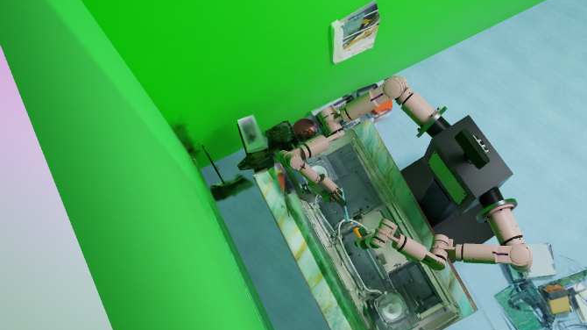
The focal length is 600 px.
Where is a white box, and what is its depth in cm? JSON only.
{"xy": [249, 134], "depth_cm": 304.4}
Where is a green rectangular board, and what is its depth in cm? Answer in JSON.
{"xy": [531, 320], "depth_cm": 337.9}
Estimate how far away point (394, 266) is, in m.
2.66
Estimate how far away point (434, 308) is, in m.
2.58
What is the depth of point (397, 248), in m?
2.23
